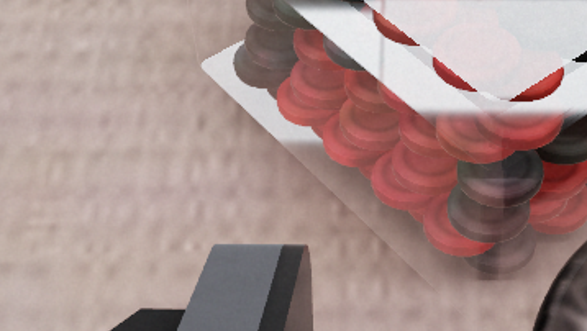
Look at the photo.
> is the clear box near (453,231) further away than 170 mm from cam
Yes.
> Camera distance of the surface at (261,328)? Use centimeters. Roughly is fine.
About 8 cm.
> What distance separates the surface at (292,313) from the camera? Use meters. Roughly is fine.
About 0.08 m.
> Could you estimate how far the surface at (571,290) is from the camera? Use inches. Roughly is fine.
About 6 in.
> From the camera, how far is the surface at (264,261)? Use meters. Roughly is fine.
About 0.09 m.
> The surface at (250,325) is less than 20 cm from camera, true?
Yes.
